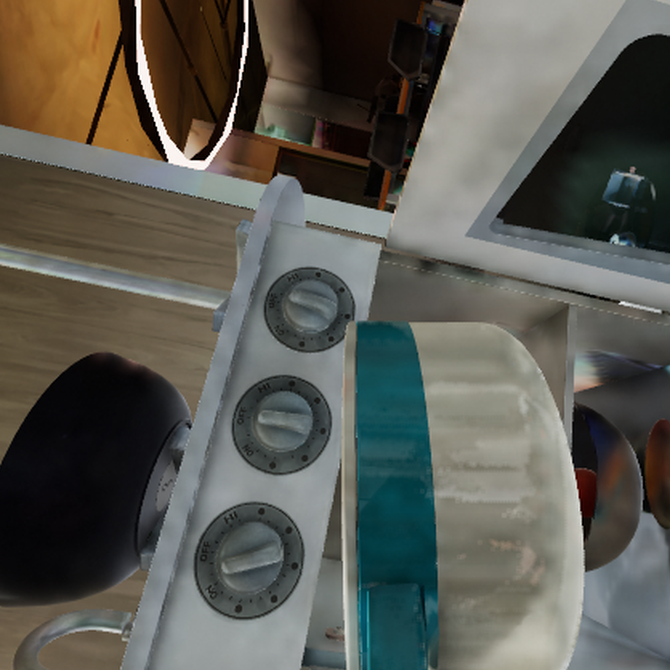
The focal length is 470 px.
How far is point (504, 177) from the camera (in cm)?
23.8
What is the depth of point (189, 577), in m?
0.250
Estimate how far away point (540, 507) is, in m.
0.110
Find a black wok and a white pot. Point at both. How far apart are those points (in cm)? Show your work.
Black wok: at (96, 425), depth ≈ 27.8 cm
White pot: at (481, 600), depth ≈ 10.7 cm
Difference across the image ≈ 19.4 cm
Depth difference = 27.8 - 10.7 = 17.1 cm
Total distance = √(difference across the image² + depth difference²) = √(19.4² + 17.1²) = 25.9 cm
